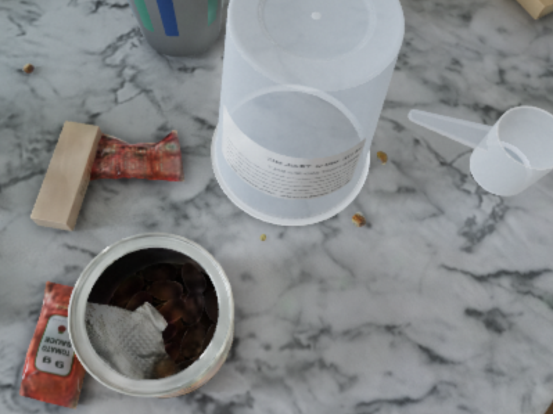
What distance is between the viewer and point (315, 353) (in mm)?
317

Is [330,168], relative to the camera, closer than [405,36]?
Yes

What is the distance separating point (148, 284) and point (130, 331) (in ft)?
0.125

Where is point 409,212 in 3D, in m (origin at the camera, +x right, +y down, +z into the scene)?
(0.093, 0.004, 0.358)

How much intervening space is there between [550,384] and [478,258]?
0.286 ft

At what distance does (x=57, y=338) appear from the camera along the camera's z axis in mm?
298

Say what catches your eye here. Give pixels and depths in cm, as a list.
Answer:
- red packet (151,161): 35.0 cm
- translucent plastic container (295,40): 23.6 cm
- wooden block (74,172): 33.6 cm
- clear measuring cup (527,135): 36.5 cm

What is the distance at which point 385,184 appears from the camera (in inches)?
14.37

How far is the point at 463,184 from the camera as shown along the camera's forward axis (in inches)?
14.53

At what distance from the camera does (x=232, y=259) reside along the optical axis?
33.6cm

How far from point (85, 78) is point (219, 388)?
0.826 feet

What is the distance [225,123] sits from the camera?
296mm

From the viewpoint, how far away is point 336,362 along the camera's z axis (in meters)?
0.316

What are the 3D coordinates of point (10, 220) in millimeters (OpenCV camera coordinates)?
(-182, 10, 336)

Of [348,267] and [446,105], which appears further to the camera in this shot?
[446,105]

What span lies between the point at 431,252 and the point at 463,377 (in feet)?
0.267

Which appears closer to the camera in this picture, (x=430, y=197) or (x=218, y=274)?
(x=218, y=274)

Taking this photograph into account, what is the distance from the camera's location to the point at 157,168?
0.348m
